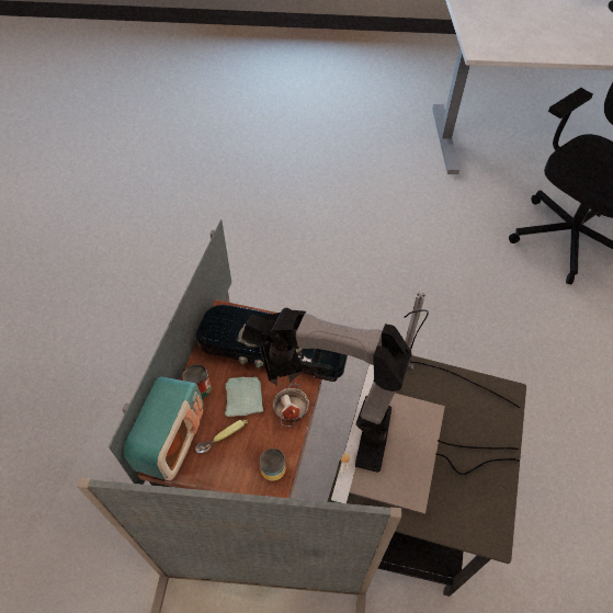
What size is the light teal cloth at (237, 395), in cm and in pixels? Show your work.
True span ≈ 10.1 cm
Edge pixels: (225, 397), (261, 394)
Apparent span = sqrt((261 - 225)^2 + (397 - 394)^2) = 36 px
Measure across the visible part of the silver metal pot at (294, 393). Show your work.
True span ≈ 9.8 cm
Edge pixels: (277, 415), (305, 393)
Apparent span = sqrt((305 - 277)^2 + (415 - 393)^2) = 36 px
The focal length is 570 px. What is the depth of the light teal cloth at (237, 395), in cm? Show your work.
Depth = focal length * true span / apparent span = 570 * 10.1 / 36 = 159.9 cm
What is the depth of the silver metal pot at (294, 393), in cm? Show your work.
Depth = focal length * true span / apparent span = 570 * 9.8 / 36 = 155.2 cm
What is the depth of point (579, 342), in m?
2.698
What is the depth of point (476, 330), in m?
2.697
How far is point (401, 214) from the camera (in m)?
3.122
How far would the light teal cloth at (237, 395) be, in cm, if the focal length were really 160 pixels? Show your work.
Depth = focal length * true span / apparent span = 160 * 10.1 / 36 = 44.9 cm
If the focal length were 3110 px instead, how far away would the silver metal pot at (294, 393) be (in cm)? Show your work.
Depth = focal length * true span / apparent span = 3110 * 9.8 / 36 = 846.6 cm
